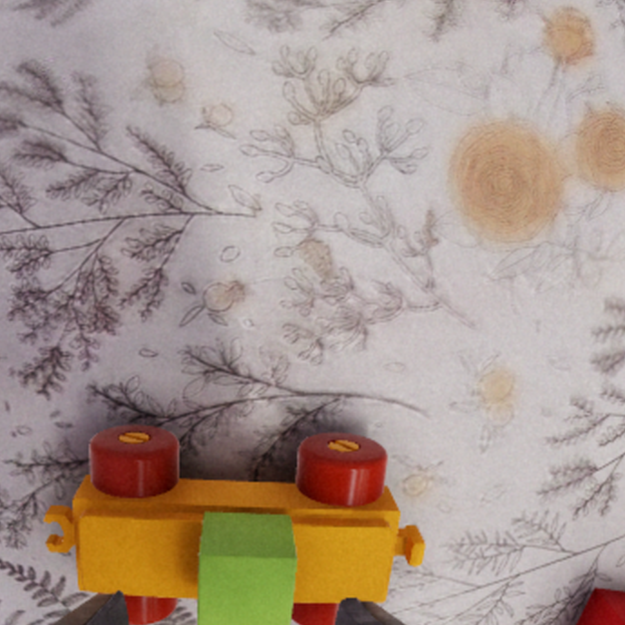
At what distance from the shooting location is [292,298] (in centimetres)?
20.1

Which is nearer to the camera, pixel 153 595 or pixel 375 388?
pixel 153 595

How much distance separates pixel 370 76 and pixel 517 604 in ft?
0.64

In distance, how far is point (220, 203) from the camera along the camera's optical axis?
0.19 metres

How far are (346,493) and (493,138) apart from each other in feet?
0.39

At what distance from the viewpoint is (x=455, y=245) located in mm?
204

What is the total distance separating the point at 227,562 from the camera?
0.508 feet

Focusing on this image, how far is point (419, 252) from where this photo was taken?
0.667 ft

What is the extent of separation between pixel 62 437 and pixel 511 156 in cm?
17.0

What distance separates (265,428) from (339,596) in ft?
0.19

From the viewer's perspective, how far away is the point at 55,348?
19.5 centimetres

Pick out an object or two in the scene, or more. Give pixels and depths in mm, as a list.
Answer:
- small green block [254, 595]: 157 mm

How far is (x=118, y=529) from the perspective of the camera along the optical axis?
0.564 feet

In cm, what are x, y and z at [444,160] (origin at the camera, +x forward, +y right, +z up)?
(19.9, 4.1, 4.7)

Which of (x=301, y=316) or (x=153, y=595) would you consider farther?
(x=301, y=316)

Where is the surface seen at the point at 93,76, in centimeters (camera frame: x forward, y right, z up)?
(18.4, -6.3, 7.3)

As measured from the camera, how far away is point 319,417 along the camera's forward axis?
208mm
